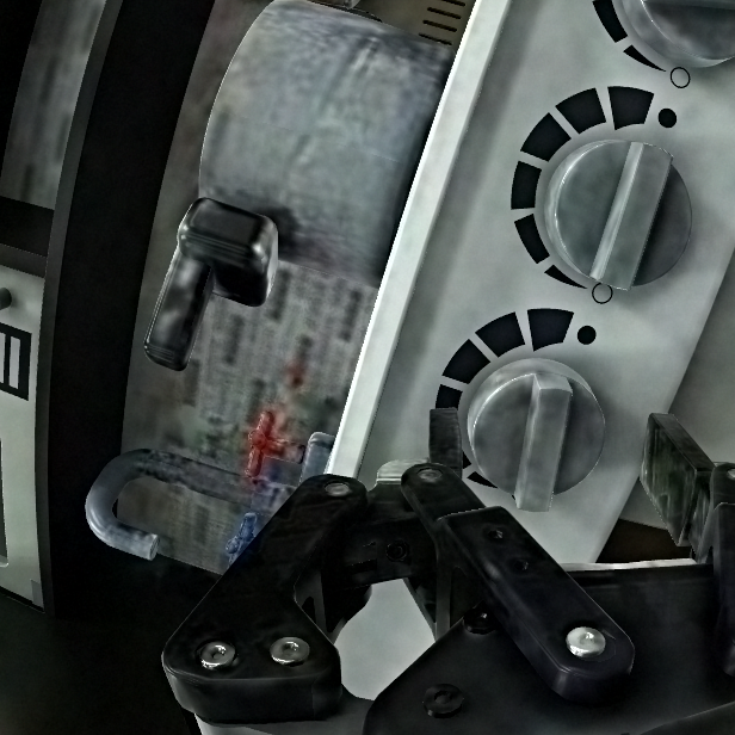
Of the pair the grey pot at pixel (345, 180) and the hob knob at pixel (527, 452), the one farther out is the grey pot.
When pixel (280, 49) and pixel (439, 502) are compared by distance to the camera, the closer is pixel (439, 502).
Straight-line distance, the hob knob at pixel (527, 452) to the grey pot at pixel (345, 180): 13 cm.
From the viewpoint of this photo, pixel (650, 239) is 15 cm away.
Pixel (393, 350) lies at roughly 17 cm from the camera.
